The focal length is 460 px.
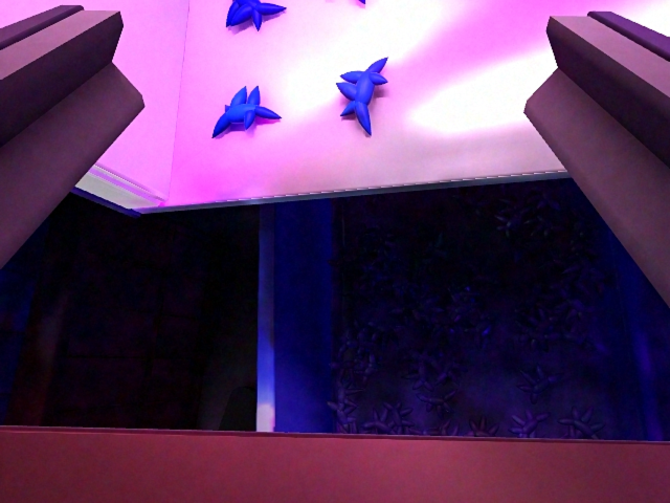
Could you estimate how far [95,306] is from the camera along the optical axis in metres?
0.897

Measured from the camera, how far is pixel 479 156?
0.750 feet

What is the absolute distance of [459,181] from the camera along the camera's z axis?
0.758 ft

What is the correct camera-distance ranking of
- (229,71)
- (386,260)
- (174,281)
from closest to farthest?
(229,71), (386,260), (174,281)

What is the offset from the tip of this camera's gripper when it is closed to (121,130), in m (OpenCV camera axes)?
(-0.042, 0.025, -0.017)

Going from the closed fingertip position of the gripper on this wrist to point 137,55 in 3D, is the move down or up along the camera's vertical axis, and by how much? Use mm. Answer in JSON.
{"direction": "up", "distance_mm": 65}

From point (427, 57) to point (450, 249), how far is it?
0.297 m

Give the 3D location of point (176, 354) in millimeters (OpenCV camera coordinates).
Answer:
(-386, 251, 1114)

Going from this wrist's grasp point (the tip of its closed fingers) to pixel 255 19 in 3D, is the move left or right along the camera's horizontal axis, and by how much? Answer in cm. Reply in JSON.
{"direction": "left", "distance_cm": 5.0}

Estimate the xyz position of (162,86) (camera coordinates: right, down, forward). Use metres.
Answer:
(-0.107, -0.103, 0.286)

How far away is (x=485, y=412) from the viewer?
47.1 cm

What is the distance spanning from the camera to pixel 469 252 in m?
0.511

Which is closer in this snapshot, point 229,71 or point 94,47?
point 94,47

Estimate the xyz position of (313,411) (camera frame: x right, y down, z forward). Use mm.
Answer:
(-26, 193, 554)

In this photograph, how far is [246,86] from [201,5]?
80 mm

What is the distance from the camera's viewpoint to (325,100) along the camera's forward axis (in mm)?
266

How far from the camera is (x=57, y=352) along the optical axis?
0.788 m

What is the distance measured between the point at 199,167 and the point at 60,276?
2.217 ft

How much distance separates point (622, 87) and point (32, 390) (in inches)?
37.02

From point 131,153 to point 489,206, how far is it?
1.270ft

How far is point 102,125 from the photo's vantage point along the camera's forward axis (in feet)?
0.278

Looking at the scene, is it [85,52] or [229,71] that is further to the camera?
[229,71]

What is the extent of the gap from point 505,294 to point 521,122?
299 millimetres

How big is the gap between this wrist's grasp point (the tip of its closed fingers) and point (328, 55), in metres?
0.177

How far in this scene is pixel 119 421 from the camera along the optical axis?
0.956m

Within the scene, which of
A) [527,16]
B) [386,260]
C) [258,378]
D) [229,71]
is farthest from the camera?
[386,260]
